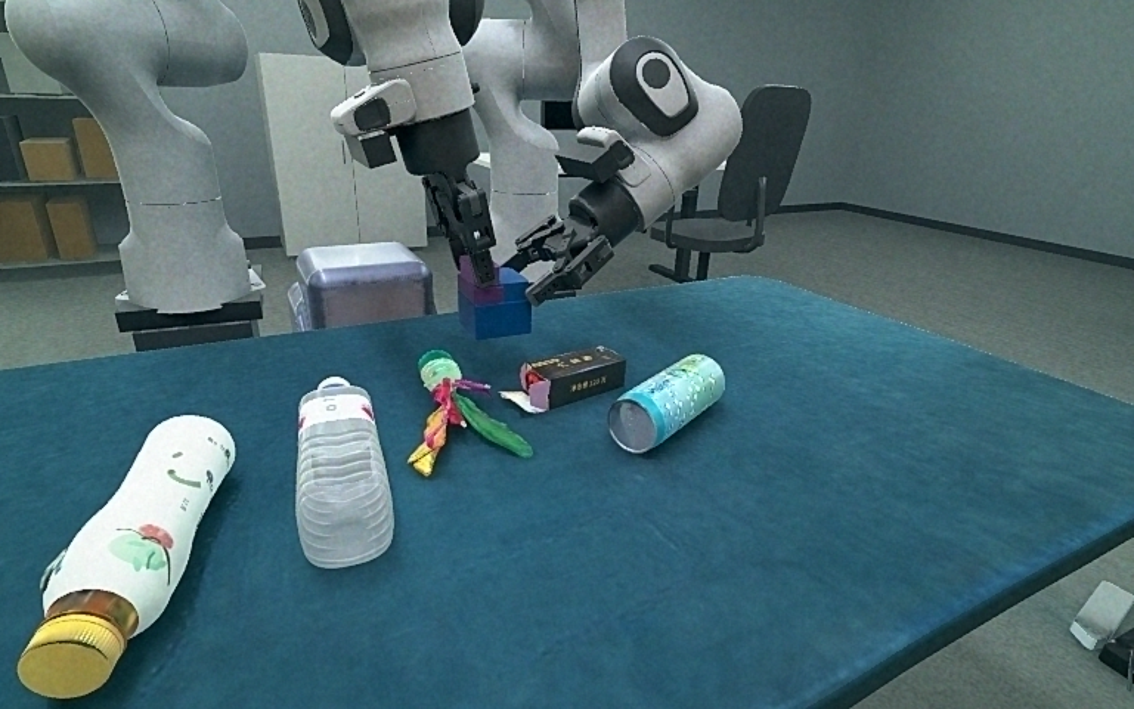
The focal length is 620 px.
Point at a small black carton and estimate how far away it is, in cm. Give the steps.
Position in the image: (610, 371)
Endpoints: (500, 394), (625, 367)
Span in the image = sqrt((625 - 500)^2 + (394 - 367)^2) = 128 px
Actual span: about 14.4 cm
Depth = focal length * actual span / span in the image = 620 * 14.4 / 128 = 69.8 cm
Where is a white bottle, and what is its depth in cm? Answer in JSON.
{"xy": [121, 575], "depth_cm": 34.0}
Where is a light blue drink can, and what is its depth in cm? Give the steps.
Position in the image: (650, 401)
Endpoints: (650, 378), (682, 426)
Span in the image = sqrt((682 - 650)^2 + (426 - 378)^2) = 58 px
Actual span: about 5.6 cm
Depth = focal length * actual span / span in the image = 620 * 5.6 / 58 = 59.9 cm
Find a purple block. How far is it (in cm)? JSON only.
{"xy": [495, 297], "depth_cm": 65.6}
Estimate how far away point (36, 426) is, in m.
0.582
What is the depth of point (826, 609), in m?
0.408
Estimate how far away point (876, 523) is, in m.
0.494
